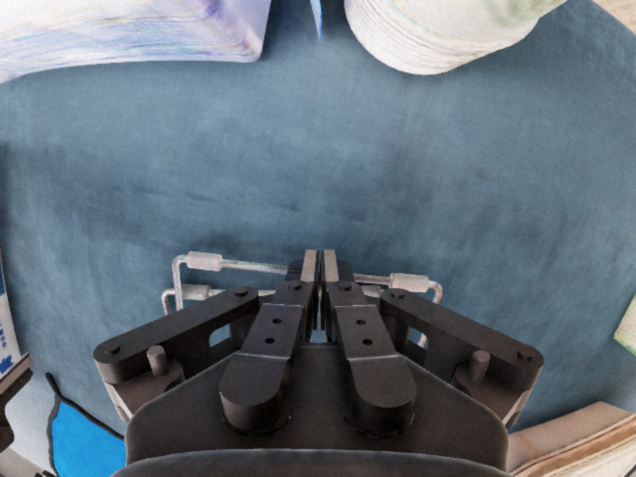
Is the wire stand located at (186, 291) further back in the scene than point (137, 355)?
Yes
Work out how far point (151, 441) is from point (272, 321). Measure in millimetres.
Approx. 44 mm
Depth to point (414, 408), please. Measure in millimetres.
Approx. 62 mm
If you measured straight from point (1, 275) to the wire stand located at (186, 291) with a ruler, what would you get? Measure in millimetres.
Approx. 196 mm
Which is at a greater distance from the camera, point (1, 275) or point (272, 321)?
Point (1, 275)
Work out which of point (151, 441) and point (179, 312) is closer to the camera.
Point (151, 441)
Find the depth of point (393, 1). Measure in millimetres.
Approx. 86 mm
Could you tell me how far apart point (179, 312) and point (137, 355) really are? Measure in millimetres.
Approx. 23 mm
